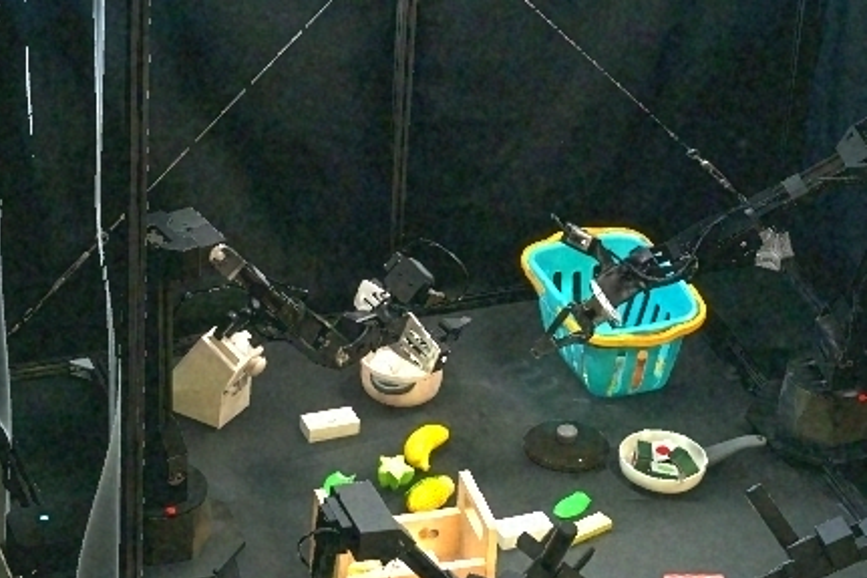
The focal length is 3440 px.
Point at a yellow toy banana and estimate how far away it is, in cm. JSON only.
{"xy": [421, 444], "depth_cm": 451.0}
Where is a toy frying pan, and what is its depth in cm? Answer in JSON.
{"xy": [735, 446], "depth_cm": 453.3}
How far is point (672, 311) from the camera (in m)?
4.701
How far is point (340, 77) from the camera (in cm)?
460.0
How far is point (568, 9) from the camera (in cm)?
466.9
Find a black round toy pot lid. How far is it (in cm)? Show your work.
Pixel: (548, 450)
Edge pixels: (523, 446), (609, 446)
Apparent size = 609 − 523 = 86 px
Actual size ≈ 11.3 cm
Depth = focal length × actual size / apparent size = 3440 × 11.3 / 86 = 452.0 cm
